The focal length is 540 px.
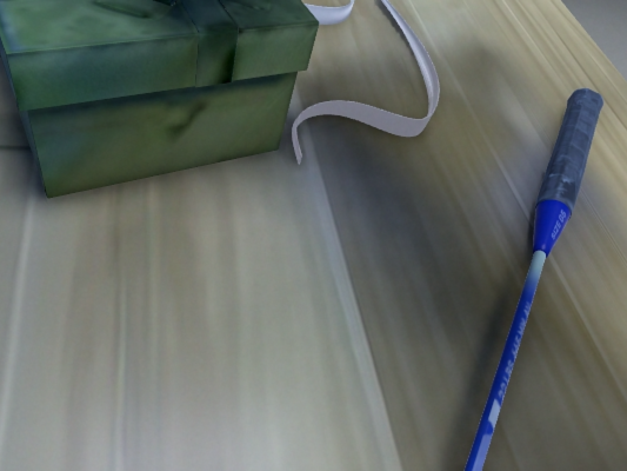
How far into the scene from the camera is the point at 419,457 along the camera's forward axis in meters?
0.26

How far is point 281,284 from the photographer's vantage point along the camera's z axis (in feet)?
0.99

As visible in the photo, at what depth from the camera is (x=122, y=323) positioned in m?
0.27

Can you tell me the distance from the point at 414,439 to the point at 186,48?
22.1 cm

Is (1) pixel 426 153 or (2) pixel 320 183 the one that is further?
(1) pixel 426 153

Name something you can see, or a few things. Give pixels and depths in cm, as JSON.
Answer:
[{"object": "green gift box", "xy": [207, 132], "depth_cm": 32.0}, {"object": "blue badminton racket", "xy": [572, 161], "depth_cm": 39.5}, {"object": "long white strip", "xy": [368, 111], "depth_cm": 39.8}]

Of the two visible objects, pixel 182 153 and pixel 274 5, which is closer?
pixel 274 5

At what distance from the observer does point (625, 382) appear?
0.32 meters

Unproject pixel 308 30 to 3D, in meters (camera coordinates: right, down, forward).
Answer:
(-0.003, -0.111, 0.293)

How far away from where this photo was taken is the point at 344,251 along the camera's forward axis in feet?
1.07

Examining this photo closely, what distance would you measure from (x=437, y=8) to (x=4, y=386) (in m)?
0.50

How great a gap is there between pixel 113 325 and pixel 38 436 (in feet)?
0.19

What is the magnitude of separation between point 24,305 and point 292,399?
138 millimetres

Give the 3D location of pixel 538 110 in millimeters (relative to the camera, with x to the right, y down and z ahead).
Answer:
(193, -108, 472)

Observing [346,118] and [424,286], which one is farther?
[346,118]

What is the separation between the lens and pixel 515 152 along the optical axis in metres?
0.43

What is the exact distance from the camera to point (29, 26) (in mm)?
235

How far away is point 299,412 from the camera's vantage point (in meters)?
0.26
